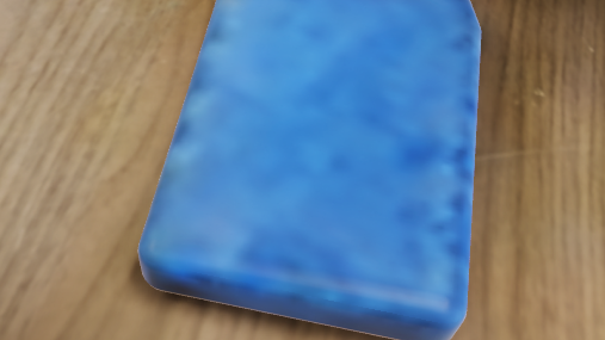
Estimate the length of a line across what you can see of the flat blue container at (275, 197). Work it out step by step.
True span: about 8.6 cm
Opposite edges: (182, 107), (473, 168)
Span in pixels = sqrt((473 - 182)^2 + (168 - 107)^2) = 297 px
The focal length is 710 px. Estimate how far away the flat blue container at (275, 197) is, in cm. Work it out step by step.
Depth = focal length * true span / span in pixels = 710 * 8.6 / 297 = 20.6 cm
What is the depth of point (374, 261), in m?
0.187
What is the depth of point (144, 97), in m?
0.238
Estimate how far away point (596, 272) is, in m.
0.216
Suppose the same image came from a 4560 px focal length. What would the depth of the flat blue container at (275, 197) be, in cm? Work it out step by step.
Depth = focal length * true span / span in pixels = 4560 * 8.6 / 297 = 132.0 cm
